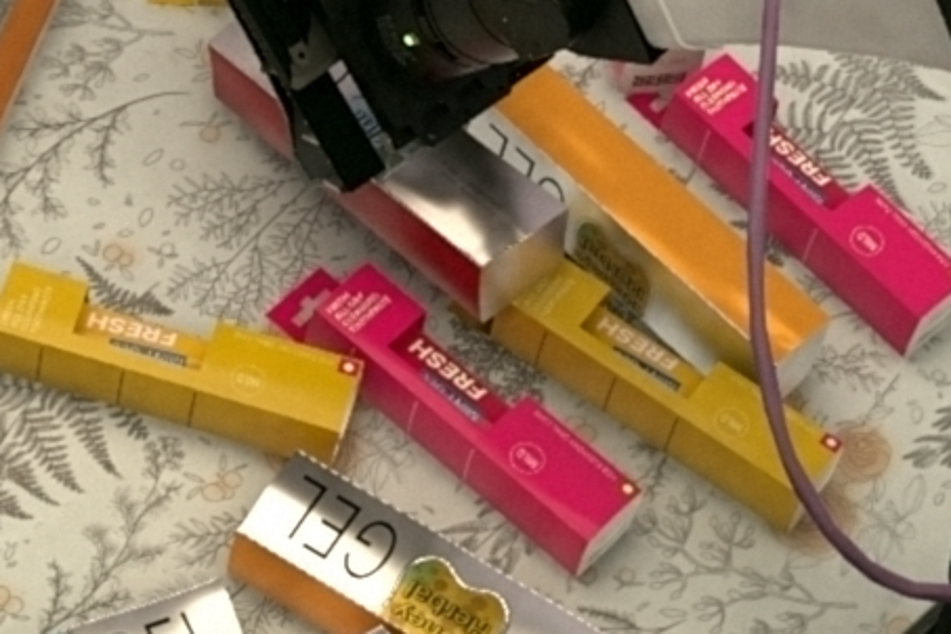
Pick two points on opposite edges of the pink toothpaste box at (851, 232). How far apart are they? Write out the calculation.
Physical size ≈ 4.8 cm
Endpoints: (813, 274), (885, 197)
Size in the image = √((885 − 813)² + (274 − 197)²) = 105 px
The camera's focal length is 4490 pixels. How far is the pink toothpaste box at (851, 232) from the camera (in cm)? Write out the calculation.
Distance from the camera = focal length × physical size / size in the image = 4490 × 4.8 / 105 = 205.3 cm
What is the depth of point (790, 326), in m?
1.940
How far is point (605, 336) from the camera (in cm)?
195.3
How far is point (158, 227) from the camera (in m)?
1.973
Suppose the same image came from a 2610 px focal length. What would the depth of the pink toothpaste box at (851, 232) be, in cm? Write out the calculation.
Distance from the camera = focal length × physical size / size in the image = 2610 × 4.8 / 105 = 119.3 cm
